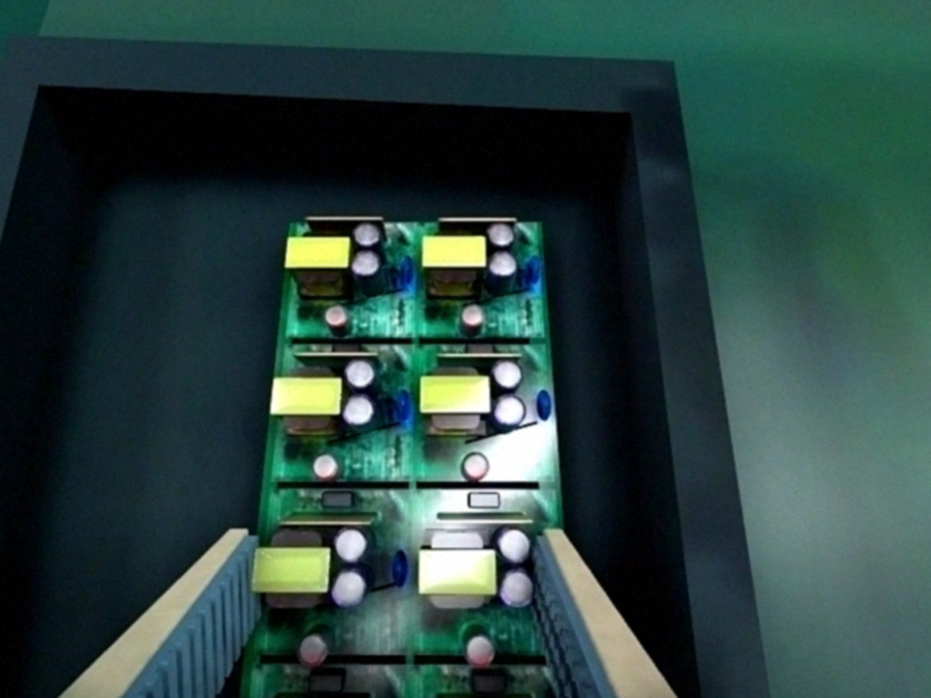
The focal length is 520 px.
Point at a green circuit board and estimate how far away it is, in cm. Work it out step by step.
Pixel: (468, 393)
Edges: (263, 474), (559, 474)
Apparent size = 559 - 263 = 296 px
Physical size ≈ 7.7 cm
Distance = focal length × physical size / apparent size = 520 × 7.7 / 296 = 13.5 cm
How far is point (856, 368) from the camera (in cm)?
16.1
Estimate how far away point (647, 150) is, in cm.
13.1
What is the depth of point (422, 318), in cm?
14.9
